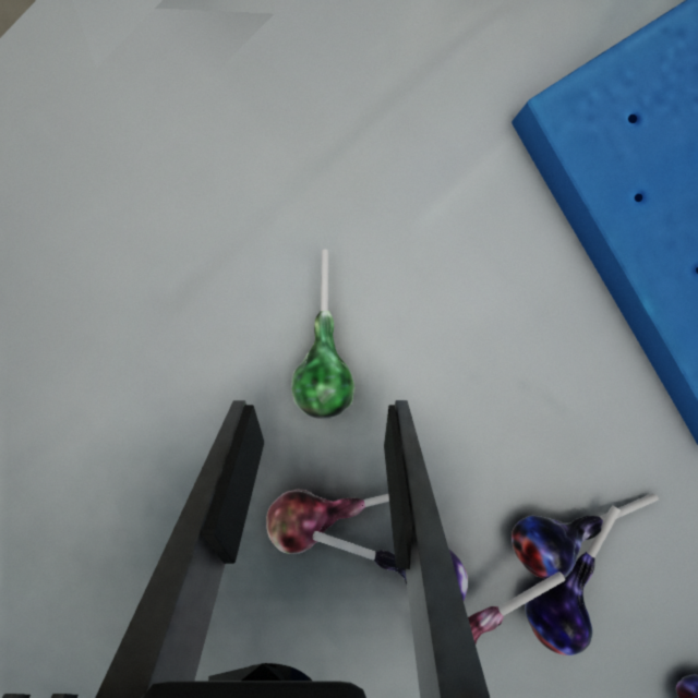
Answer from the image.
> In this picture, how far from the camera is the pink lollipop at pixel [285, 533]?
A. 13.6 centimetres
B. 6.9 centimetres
A
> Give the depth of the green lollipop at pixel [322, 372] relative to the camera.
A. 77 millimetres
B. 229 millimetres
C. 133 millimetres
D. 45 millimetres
C
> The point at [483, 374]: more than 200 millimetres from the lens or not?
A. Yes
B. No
B
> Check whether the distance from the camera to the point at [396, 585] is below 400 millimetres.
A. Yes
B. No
A
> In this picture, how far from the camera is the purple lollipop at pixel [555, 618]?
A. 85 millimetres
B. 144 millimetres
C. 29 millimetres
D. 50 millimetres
B
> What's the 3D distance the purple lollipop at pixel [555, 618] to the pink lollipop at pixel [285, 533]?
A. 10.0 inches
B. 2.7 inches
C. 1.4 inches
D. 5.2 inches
D
